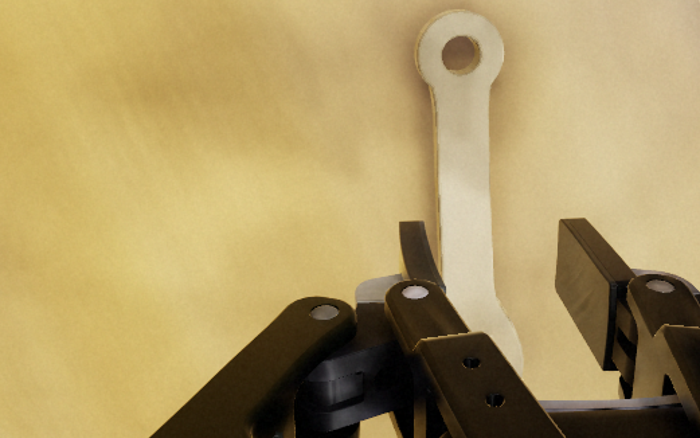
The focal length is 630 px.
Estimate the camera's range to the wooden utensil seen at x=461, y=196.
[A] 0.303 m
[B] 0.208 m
B
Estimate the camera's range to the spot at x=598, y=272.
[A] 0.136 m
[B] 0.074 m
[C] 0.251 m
A
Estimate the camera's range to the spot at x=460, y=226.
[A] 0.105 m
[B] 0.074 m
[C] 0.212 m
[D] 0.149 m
C
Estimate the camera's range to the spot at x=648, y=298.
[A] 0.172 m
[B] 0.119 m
B
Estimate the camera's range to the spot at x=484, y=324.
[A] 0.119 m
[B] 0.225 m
B
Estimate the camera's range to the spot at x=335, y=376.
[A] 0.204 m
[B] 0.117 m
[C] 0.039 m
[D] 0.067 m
B
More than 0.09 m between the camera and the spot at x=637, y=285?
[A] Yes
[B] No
A
